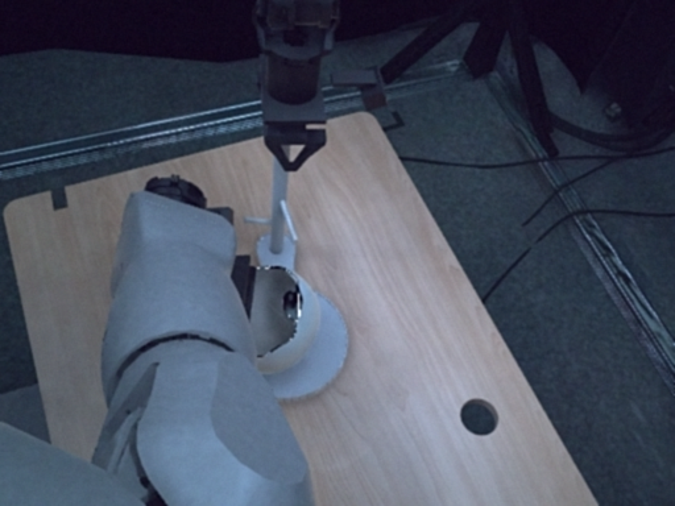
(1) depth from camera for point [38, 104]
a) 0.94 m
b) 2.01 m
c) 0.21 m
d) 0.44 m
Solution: b
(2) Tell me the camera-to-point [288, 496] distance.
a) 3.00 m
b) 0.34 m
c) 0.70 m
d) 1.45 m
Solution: b
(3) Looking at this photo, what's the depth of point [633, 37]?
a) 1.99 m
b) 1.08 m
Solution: a
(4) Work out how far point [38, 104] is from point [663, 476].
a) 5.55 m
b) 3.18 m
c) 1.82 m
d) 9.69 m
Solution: c
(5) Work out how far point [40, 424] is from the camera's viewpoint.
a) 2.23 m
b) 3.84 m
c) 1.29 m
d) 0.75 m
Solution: c
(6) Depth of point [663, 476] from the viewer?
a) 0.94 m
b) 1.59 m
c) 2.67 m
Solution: b
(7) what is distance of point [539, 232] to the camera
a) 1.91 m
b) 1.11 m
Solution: a
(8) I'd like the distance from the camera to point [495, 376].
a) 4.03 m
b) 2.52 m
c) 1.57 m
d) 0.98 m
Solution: d
